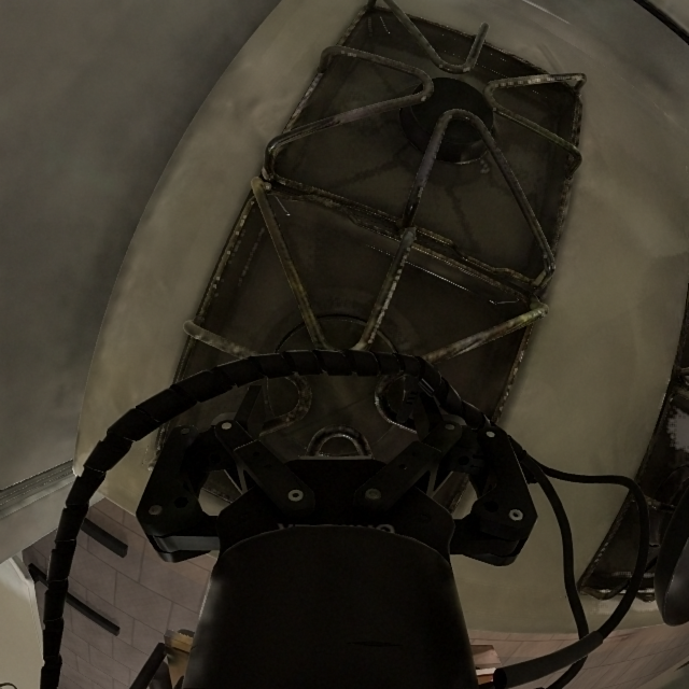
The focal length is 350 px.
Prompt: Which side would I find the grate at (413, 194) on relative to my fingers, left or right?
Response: Right

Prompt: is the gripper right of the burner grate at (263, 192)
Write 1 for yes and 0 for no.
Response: 1

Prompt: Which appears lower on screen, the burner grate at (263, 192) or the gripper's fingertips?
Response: The gripper's fingertips

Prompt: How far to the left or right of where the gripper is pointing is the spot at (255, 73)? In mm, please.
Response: 67 millimeters to the left

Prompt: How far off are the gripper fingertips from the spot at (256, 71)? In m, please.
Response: 0.253 meters

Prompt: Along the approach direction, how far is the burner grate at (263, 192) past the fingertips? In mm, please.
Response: 31 millimeters

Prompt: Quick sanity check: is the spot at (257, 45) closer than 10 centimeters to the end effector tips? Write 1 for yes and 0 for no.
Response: 0

